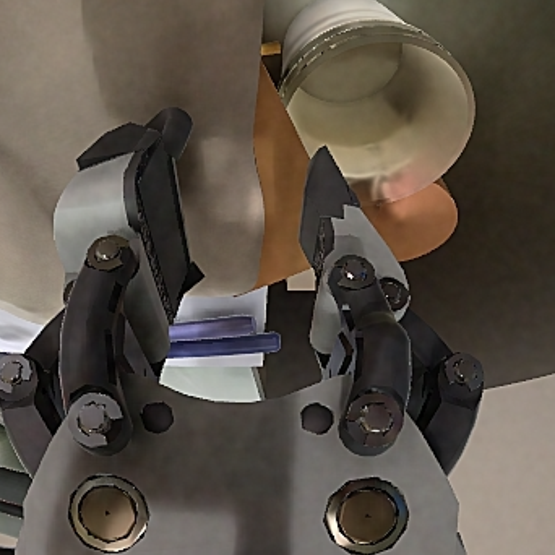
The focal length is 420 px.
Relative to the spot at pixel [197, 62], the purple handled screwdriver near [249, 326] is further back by 105 millimetres.
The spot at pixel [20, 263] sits 160 millimetres from the camera.
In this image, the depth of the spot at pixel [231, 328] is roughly 201 millimetres.
